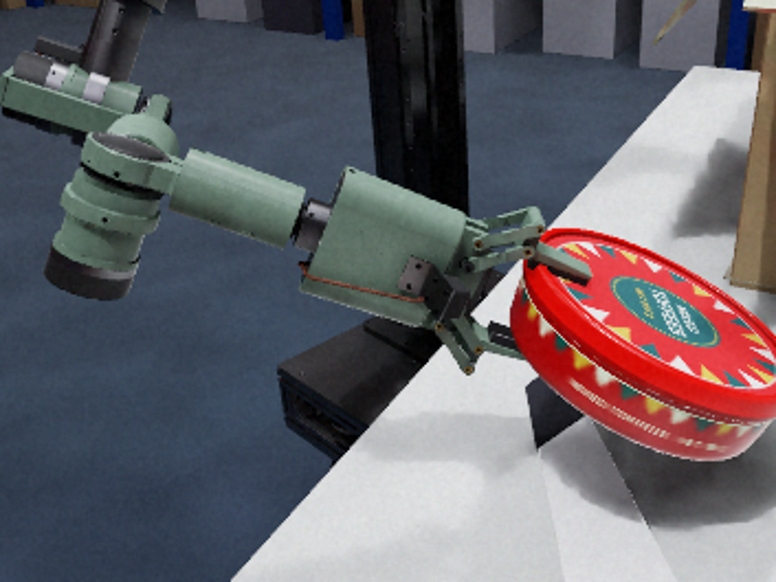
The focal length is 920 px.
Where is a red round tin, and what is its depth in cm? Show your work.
Location: (539, 343)
Opposite edges: (510, 313), (740, 453)
Size in the image = sqrt((740 - 510)**2 + (453 - 313)**2) = 269 px
Physical size ~ 20.2 cm
Depth = focal length * physical size / size in the image = 920 * 20.2 / 269 = 69.1 cm
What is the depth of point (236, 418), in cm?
212.9
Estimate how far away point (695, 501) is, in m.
0.764
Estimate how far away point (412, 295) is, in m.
0.676
